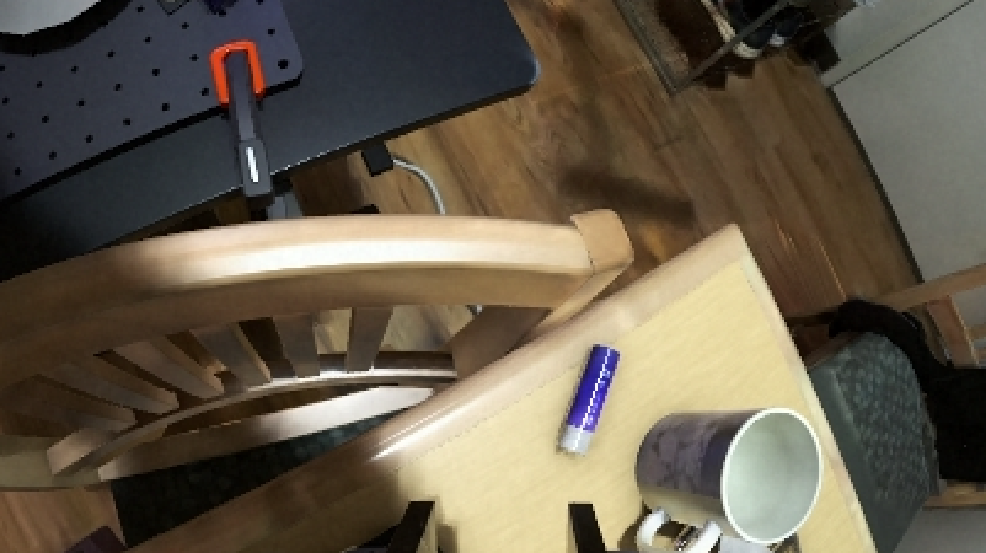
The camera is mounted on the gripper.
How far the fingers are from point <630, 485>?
Roughly 23.2 centimetres.
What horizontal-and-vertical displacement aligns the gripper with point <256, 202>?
13.1 centimetres to the left, 10.8 centimetres up.
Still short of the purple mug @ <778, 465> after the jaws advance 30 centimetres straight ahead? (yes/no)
No.
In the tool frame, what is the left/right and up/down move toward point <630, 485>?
7.8 centimetres to the right, 6.7 centimetres down.
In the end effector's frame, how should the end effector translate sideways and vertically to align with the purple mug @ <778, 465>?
16.7 centimetres to the right, 5.1 centimetres down.
